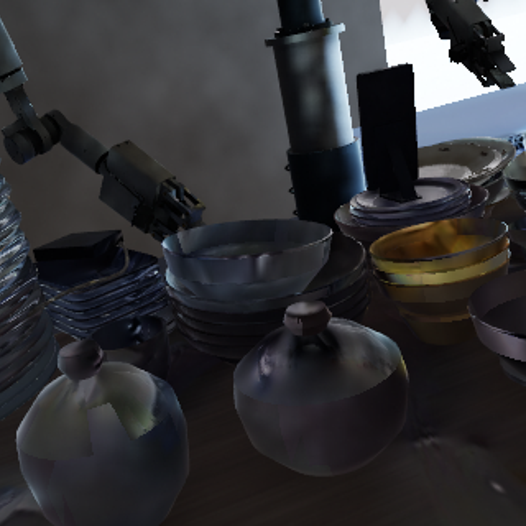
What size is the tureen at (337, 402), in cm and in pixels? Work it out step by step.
Real size: about 13.4 cm
Opposite edges: (246, 353), (397, 434)
Size in the image = sqrt((397 - 246)^2 + (434 - 353)^2) = 171 px
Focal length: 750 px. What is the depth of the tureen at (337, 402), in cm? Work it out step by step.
Distance from the camera = focal length * real size / size in the image = 750 * 13.4 / 171 = 58.8 cm
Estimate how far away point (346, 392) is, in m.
0.551
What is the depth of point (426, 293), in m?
0.721
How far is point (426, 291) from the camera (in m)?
0.720
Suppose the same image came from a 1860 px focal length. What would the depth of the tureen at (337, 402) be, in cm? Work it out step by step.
Distance from the camera = focal length * real size / size in the image = 1860 * 13.4 / 171 = 145.8 cm
